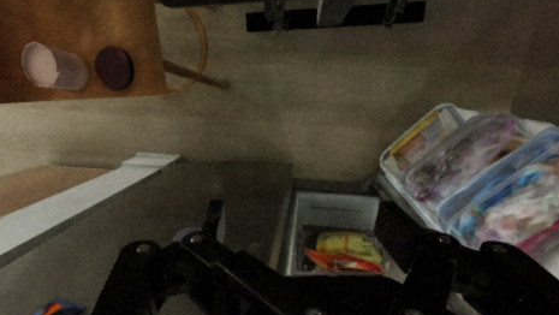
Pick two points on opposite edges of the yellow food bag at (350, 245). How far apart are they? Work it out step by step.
True size ~ 19.7 cm
Edges: (317, 239), (378, 250)
Size in the image = sqrt((378 - 317)**2 + (250 - 239)**2) = 62 px
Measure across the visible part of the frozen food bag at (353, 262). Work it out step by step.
True size ~ 23.1 cm
Edges: (307, 256), (382, 267)
Size in the image = sqrt((382 - 307)**2 + (267 - 256)**2) = 76 px
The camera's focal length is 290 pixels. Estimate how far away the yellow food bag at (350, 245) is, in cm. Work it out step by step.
Distance from the camera = focal length * true size / size in the image = 290 * 19.7 / 62 = 92.1 cm
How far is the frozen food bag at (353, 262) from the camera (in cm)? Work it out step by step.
Distance from the camera = focal length * true size / size in the image = 290 * 23.1 / 76 = 88.1 cm
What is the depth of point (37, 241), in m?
0.700
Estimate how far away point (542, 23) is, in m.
0.978
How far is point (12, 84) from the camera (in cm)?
69.6
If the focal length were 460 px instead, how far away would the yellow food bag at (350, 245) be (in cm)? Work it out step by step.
Distance from the camera = focal length * true size / size in the image = 460 * 19.7 / 62 = 146.2 cm
